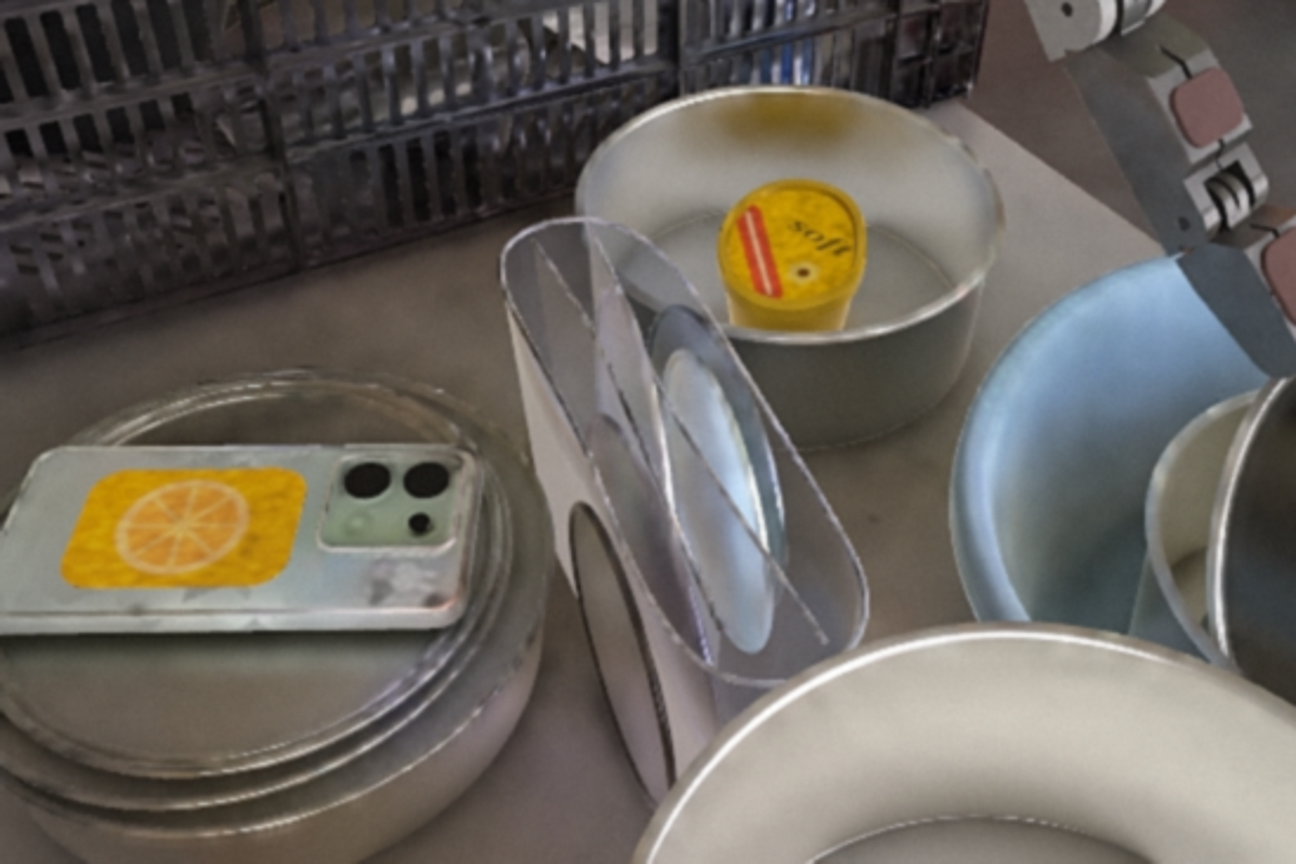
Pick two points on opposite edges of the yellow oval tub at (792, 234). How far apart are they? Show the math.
Real span ≈ 6.8 cm
Edge pixels: (717, 256), (866, 256)
Apparent span = 866 − 717 = 149 px
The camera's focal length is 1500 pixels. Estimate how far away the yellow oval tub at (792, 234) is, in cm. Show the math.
Depth = focal length × real span / apparent span = 1500 × 6.8 / 149 = 68.5 cm
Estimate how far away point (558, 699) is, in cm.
55.3
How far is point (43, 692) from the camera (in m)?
0.483
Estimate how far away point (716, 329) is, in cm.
53.9
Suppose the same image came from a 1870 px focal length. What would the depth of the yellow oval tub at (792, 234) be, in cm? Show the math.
Depth = focal length × real span / apparent span = 1870 × 6.8 / 149 = 85.3 cm
